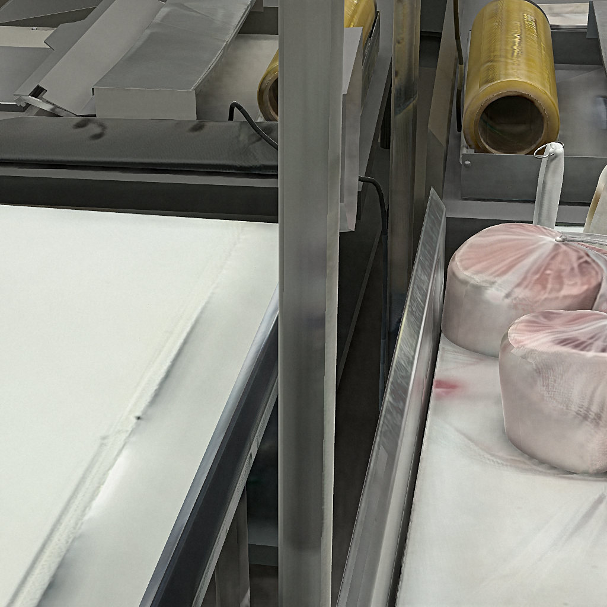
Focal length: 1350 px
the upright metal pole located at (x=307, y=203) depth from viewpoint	0.61 m.
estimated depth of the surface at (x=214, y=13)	1.81 m.
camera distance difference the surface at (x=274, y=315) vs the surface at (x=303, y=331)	0.47 m.
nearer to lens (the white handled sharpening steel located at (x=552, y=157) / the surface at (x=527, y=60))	The white handled sharpening steel located at (x=552, y=157).
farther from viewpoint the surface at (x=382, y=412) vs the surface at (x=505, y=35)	The surface at (x=505, y=35).
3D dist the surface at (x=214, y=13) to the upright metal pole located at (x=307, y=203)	1.25 m.
